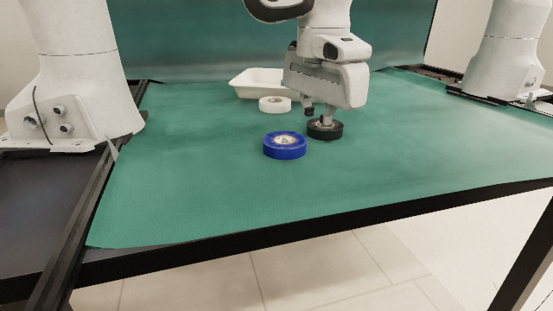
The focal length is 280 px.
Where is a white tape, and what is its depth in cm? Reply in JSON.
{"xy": [281, 103], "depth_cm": 65.0}
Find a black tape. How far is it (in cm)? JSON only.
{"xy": [336, 130], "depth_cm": 51.0}
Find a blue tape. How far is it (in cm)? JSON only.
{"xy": [271, 148], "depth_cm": 44.6}
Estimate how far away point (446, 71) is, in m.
1.026
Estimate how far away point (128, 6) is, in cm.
78.2
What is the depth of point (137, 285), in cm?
108.2
